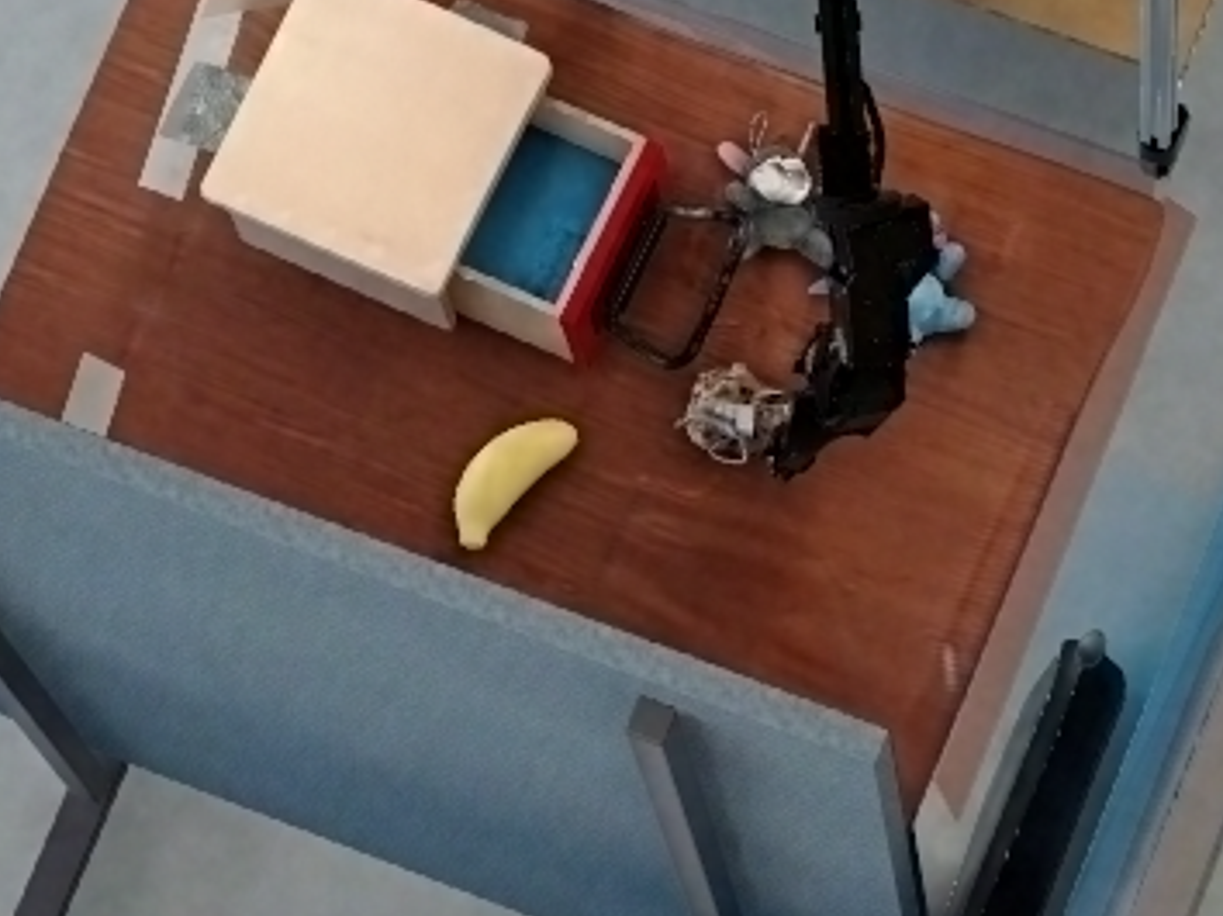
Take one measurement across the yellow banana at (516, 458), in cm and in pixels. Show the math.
Actual size ≈ 8.0 cm
Edges: (459, 521), (555, 418)
Size in pixels = √((555 − 459)² + (521 − 418)²) = 141 px
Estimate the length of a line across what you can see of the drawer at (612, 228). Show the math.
Actual size ≈ 13.6 cm
Edges: (557, 355), (652, 140)
Size in pixels = √((652 − 557)² + (355 − 140)²) = 235 px
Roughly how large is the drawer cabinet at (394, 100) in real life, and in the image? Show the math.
Actual size ≈ 16.7 cm
Edges: (319, 272), (436, 7)
Size in pixels = √((436 − 319)² + (272 − 7)²) = 290 px
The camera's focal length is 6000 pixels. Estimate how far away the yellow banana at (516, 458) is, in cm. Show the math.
Depth = focal length × actual size ÷ size in pixels = 6000 × 8.0 ÷ 141 = 340.4 cm
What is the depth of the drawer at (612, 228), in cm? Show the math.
Depth = focal length × actual size ÷ size in pixels = 6000 × 13.6 ÷ 235 = 347.2 cm
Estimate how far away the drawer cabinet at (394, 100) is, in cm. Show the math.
Depth = focal length × actual size ÷ size in pixels = 6000 × 16.7 ÷ 290 = 345.5 cm
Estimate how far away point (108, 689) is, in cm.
374.5
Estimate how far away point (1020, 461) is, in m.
3.35
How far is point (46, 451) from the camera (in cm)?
309.9
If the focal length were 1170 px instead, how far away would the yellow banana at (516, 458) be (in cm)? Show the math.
Depth = focal length × actual size ÷ size in pixels = 1170 × 8.0 ÷ 141 = 66.4 cm
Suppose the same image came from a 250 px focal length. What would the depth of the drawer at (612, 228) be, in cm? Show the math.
Depth = focal length × actual size ÷ size in pixels = 250 × 13.6 ÷ 235 = 14.5 cm
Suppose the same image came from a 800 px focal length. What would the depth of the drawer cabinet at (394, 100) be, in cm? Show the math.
Depth = focal length × actual size ÷ size in pixels = 800 × 16.7 ÷ 290 = 46.1 cm
